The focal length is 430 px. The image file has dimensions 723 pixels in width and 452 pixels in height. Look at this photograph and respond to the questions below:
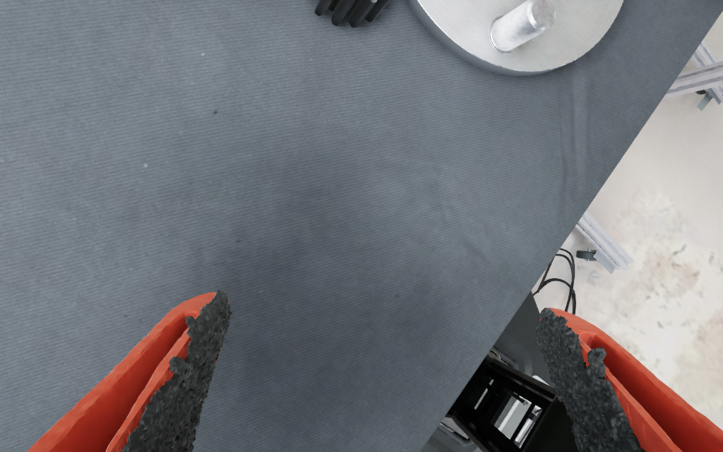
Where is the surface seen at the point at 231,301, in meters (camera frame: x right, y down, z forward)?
(-0.053, 0.031, 0.175)

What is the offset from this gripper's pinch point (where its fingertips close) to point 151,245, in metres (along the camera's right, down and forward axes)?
(-0.086, -0.017, 0.063)

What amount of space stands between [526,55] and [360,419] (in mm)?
186

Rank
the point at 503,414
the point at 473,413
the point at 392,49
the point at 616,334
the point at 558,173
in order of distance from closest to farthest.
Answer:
the point at 392,49
the point at 558,173
the point at 473,413
the point at 503,414
the point at 616,334

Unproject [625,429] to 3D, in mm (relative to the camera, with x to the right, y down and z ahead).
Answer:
(42, 32, 68)

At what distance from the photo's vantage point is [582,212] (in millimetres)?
228

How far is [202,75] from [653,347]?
5.928 ft

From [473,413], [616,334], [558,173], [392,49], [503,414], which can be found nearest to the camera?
[392,49]

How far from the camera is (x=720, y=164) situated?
158.1cm

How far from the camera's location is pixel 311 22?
0.589 feet

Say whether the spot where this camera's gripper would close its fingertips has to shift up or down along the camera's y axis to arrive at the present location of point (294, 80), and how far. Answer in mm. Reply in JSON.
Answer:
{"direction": "up", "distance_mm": 85}

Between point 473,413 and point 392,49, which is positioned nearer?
point 392,49

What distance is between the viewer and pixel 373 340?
0.639ft

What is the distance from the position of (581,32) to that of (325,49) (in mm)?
130

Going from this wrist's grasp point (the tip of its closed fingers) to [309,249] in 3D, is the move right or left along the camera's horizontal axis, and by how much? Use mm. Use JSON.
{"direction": "left", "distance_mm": 28}

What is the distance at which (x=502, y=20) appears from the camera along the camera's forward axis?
0.190 meters

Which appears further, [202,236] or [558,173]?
[558,173]

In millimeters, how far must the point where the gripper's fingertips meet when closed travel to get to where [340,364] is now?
98

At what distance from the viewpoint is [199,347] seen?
7.9 centimetres

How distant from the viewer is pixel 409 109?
0.640ft

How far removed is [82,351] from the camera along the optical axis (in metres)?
0.159

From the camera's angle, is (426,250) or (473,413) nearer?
(426,250)

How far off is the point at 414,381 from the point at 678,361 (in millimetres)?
1813

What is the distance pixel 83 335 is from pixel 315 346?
3.48 inches

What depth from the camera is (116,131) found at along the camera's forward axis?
0.159 metres

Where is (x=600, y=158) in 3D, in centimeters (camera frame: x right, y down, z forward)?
(12.8, -3.6, 23.1)

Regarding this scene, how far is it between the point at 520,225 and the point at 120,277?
18.1 centimetres
